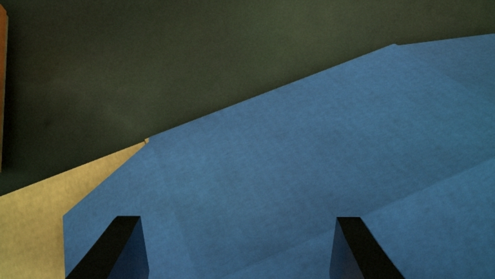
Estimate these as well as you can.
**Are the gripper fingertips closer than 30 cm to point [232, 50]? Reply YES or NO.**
YES

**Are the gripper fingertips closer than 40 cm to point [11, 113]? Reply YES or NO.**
YES

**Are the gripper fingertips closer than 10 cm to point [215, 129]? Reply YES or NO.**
NO

